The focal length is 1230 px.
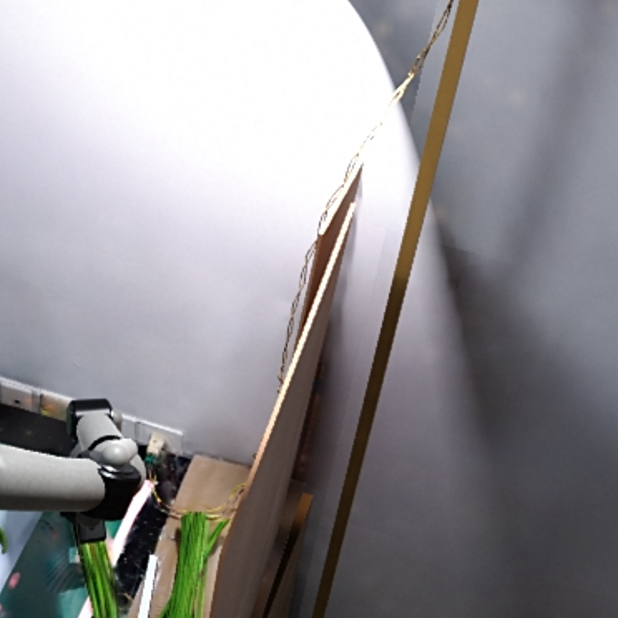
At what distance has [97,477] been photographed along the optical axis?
157.3cm

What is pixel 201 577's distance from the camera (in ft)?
6.489

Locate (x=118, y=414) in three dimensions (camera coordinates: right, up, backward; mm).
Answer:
(-290, -162, -1900)

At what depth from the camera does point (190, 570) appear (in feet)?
6.473

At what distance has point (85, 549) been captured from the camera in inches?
79.72

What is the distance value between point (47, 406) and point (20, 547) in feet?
0.968

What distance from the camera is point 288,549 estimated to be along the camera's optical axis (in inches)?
82.50

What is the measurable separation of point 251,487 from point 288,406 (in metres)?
0.200

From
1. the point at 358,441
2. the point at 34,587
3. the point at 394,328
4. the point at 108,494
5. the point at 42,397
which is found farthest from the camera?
the point at 42,397

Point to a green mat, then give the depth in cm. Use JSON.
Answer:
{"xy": [52, 575], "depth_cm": 199.6}

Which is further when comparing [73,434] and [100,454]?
[73,434]

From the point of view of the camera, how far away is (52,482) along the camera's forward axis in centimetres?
151.3

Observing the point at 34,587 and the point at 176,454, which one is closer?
the point at 34,587

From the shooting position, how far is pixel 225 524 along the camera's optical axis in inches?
80.82

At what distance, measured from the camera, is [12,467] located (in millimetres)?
1472

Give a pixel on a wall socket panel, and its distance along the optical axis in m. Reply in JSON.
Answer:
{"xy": [27, 397], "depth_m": 2.238}

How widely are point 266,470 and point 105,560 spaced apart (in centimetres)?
70.5

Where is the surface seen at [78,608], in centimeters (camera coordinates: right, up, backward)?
(-36.1, -47.2, -195.7)

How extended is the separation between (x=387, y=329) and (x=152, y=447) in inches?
25.75
